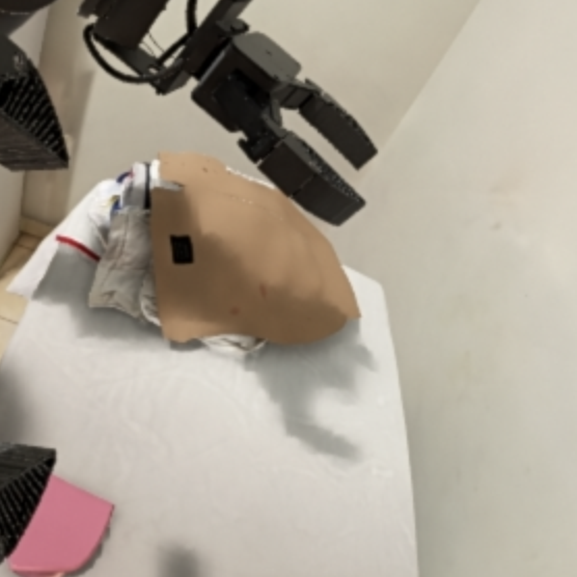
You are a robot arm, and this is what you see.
[request] Can you tell me which is farther away, point 55,48 or point 262,46?
Options: point 55,48 | point 262,46
[reply] point 55,48
[request] depth of point 306,194
Options: 29 centimetres | 17 centimetres
[reply] 29 centimetres
[request] Which is the far one, point 322,177 or point 179,106?
Options: point 322,177 | point 179,106
[reply] point 179,106
[request] Let me check the distance from point 179,106 to point 306,194.
Options: 126 centimetres | 225 centimetres
[reply] 126 centimetres
[request] Tell me the distance from the viewpoint to point 260,115.
Options: 17 centimetres | 29 centimetres | 49 centimetres
[reply] 29 centimetres
[request] Determine the distance from point 322,177 to point 260,115.
Options: 6 centimetres | 3 centimetres
[reply] 6 centimetres
[request] Determine the distance from point 55,48 to point 92,142.
Options: 64 centimetres | 20 centimetres | 11 centimetres | 36 centimetres
[reply] 36 centimetres
[request] Guess how far point 92,142 is from the lens.
Options: 295 centimetres | 146 centimetres
[reply] 146 centimetres
